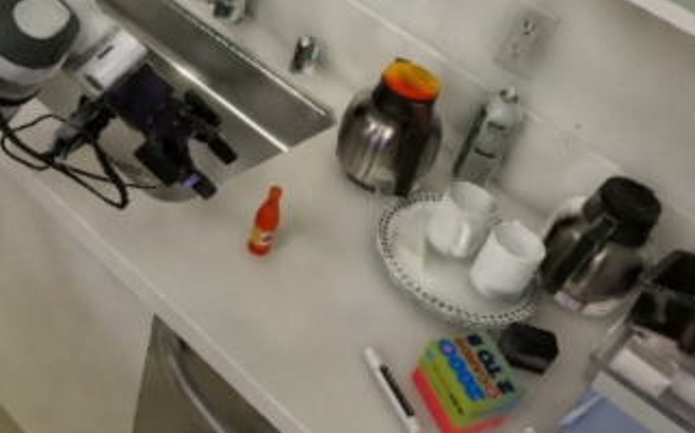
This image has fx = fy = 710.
In this image, the depth of the thermos carafe seen at 587,276 is roughly 1023 mm.
The surface at 566,117 is at a depth of 1150 mm.
Seen from the camera, the white mug seen at 516,267 lies at a depth of 960 mm.
Along the camera's viewing axis, the small red sauce bottle seen at 269,228 is 936 mm out.
The range from the camera to the surface at 600,3 is 1042 mm.
